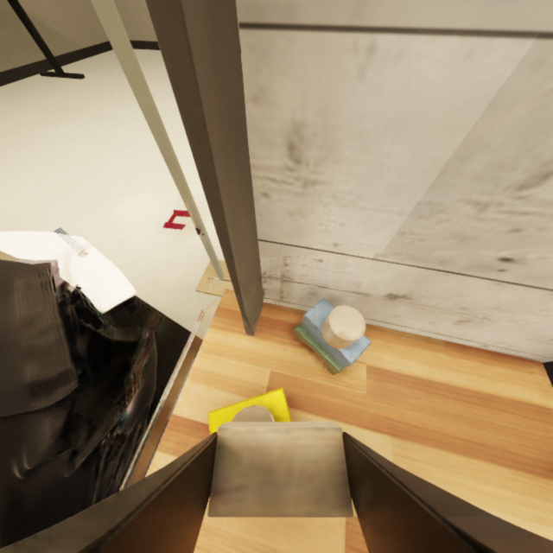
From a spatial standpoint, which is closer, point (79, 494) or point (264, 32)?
point (264, 32)

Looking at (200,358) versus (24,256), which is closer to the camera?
(200,358)

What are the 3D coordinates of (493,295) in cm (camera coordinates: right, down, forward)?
(16.7, 1.5, 14.9)

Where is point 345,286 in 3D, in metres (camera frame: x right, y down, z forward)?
(0.065, 0.009, 0.185)

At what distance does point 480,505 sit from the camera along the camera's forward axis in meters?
0.16

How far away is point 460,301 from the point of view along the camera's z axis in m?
0.17

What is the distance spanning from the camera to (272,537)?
15.2 cm

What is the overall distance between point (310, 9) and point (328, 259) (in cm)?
12.4

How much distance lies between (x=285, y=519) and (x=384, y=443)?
0.10 m

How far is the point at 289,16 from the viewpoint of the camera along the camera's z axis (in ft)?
0.20

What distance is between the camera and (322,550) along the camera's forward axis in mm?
149

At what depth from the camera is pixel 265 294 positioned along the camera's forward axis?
0.24 meters

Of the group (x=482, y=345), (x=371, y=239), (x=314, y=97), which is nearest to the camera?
(x=314, y=97)

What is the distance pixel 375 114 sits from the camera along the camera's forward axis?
0.255 feet

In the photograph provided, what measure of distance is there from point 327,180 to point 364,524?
5.69 inches

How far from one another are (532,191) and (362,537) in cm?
25.6

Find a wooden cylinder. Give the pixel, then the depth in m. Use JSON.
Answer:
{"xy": [339, 320], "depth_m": 0.155}

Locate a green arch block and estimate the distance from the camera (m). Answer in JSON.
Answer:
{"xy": [304, 338], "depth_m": 0.206}

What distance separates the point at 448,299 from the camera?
16.5 cm

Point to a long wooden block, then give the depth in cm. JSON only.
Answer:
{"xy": [262, 487], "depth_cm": 8.1}
